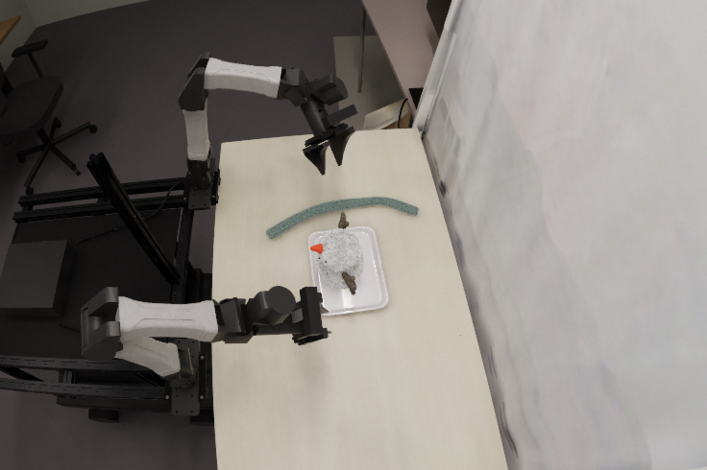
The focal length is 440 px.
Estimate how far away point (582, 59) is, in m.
0.612
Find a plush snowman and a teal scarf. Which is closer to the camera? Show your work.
Plush snowman: pixel (336, 244), depth ≈ 105.1 cm
Teal scarf: pixel (298, 219), depth ≈ 127.7 cm
Depths: 105.1 < 127.7
Closer to the camera: plush snowman
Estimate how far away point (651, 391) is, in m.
0.515
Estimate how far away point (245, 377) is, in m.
1.034
